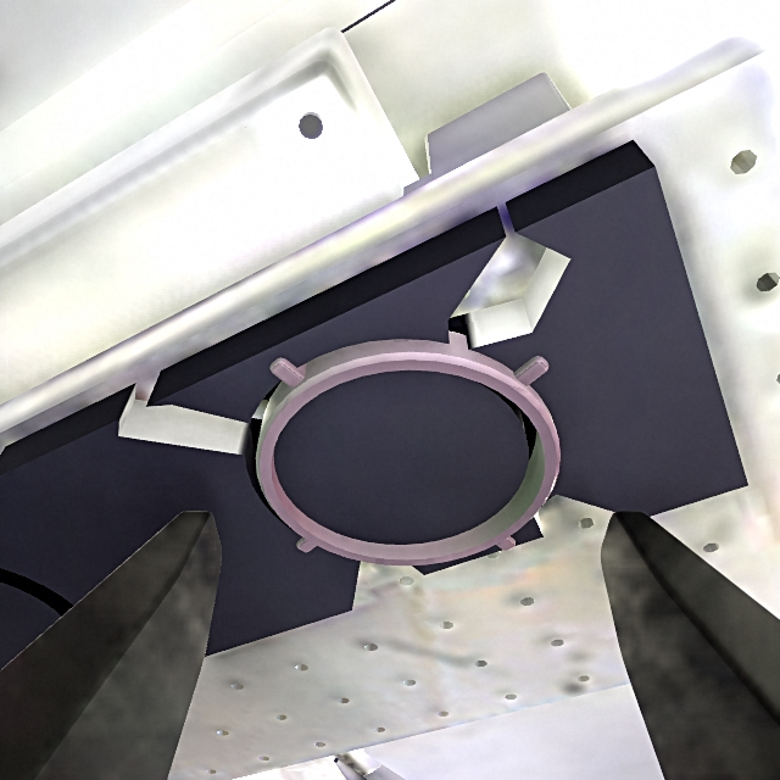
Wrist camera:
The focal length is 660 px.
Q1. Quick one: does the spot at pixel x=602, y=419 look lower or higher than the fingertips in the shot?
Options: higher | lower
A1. higher

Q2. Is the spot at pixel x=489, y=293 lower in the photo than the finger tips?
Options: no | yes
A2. no

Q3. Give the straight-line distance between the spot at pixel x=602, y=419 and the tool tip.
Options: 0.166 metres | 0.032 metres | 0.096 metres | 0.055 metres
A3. 0.032 metres

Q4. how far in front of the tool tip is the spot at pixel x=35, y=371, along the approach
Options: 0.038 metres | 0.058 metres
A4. 0.038 metres

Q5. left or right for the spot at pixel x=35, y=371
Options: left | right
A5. left

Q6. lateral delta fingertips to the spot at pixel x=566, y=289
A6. right by 0.019 metres

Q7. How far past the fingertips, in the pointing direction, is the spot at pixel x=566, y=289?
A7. 0.012 metres

